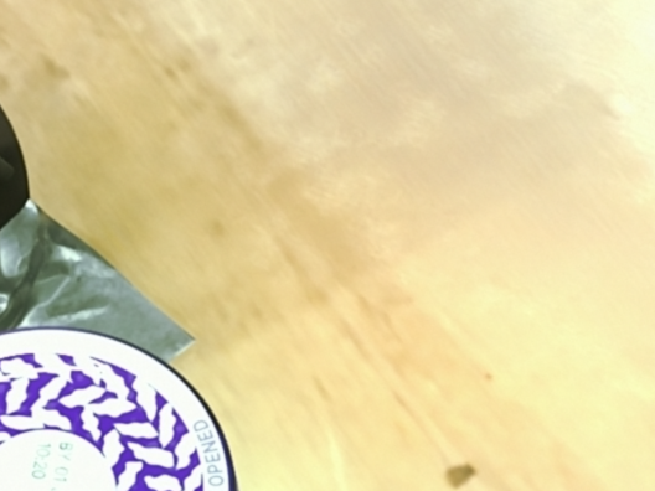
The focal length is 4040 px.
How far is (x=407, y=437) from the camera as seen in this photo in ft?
2.755

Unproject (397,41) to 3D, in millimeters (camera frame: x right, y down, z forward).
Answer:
(15, -45, 890)

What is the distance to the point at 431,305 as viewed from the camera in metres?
0.856

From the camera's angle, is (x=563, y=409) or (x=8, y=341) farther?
(x=563, y=409)

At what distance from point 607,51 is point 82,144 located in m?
0.117

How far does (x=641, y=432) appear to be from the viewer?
2.760 ft

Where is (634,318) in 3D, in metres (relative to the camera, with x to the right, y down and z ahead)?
(0.065, 0.015, 0.855)

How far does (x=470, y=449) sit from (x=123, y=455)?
16.3cm

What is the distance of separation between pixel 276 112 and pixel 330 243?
0.035 m

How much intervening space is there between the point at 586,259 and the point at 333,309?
0.056 metres

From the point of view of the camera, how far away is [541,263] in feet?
2.828

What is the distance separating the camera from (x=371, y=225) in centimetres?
86.6

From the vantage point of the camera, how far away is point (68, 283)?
857mm

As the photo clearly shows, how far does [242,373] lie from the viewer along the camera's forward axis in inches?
33.34

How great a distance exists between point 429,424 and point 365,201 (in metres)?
0.056

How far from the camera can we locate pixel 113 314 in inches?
33.60

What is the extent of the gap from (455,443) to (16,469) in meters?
0.172

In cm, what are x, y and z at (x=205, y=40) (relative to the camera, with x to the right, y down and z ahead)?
(-2.7, -4.5, 89.0)

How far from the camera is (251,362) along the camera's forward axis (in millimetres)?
848
